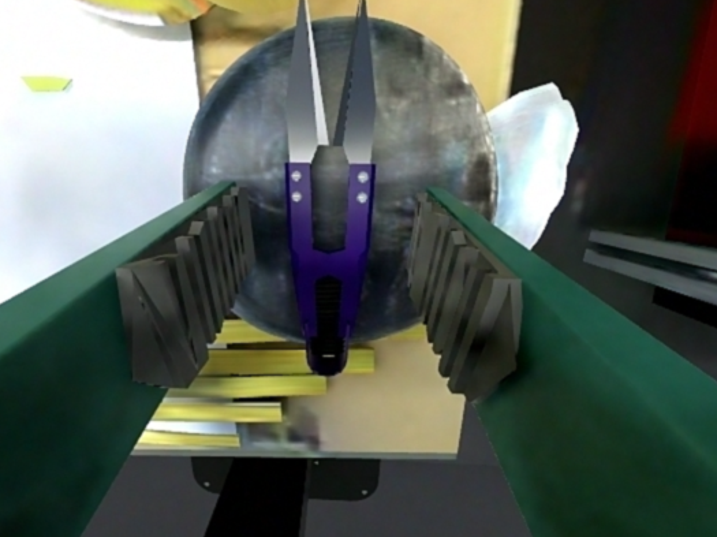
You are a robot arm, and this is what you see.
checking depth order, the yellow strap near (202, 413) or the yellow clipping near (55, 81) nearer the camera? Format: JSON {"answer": "yellow clipping"}
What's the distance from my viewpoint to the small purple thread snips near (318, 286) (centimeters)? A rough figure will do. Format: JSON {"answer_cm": 9}
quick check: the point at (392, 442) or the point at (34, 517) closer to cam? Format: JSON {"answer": "point at (34, 517)"}
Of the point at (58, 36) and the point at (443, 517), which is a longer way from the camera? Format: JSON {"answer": "point at (443, 517)"}
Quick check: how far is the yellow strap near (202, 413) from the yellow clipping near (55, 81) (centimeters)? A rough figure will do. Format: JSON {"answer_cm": 20}
